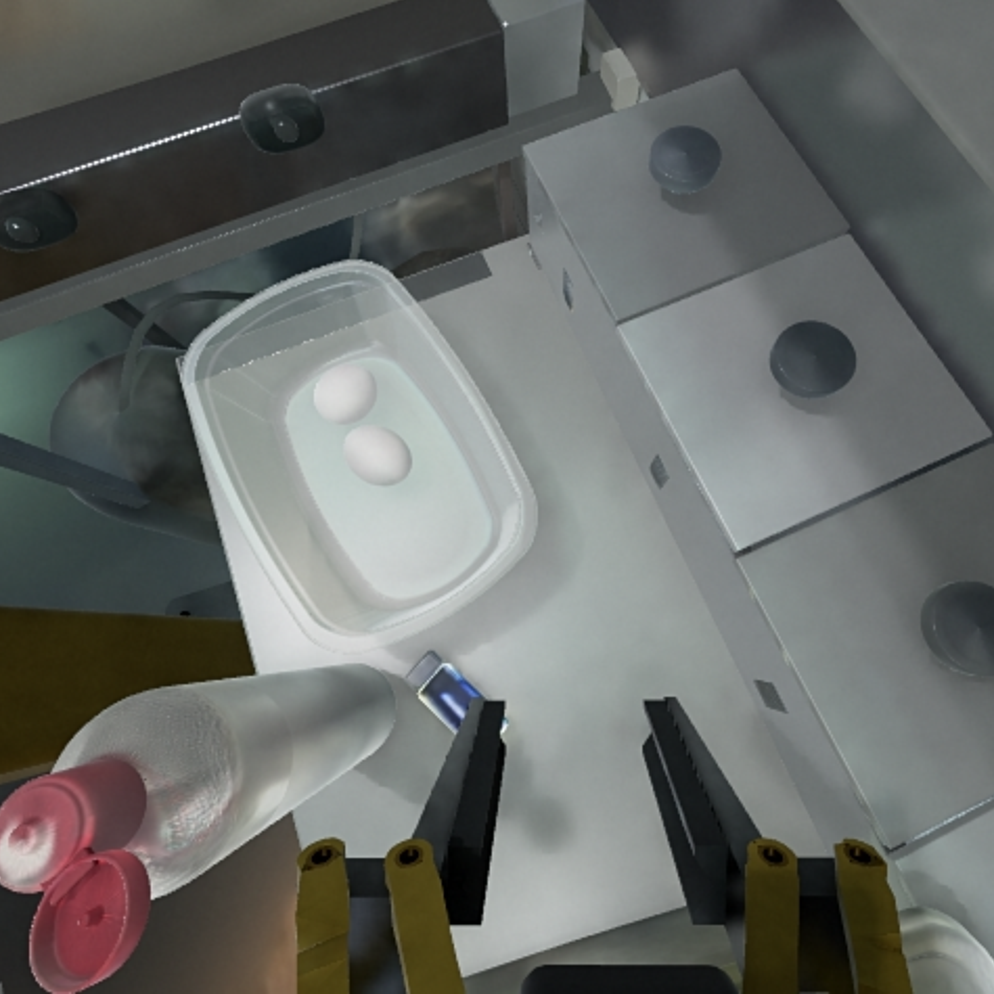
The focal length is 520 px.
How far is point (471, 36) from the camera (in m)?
0.415
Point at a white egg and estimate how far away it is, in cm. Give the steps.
Location: (344, 400)
Edge pixels: (345, 364), (345, 424)
Span in pixels = 424 - 364 = 60 px
True span ≈ 4.4 cm
Depth = focal length * true span / span in pixels = 520 * 4.4 / 60 = 38.1 cm
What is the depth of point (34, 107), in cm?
38.6
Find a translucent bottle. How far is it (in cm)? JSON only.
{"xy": [199, 775], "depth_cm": 16.0}
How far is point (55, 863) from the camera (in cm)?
12.8
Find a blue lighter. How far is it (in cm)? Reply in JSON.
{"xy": [442, 687], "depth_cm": 35.4}
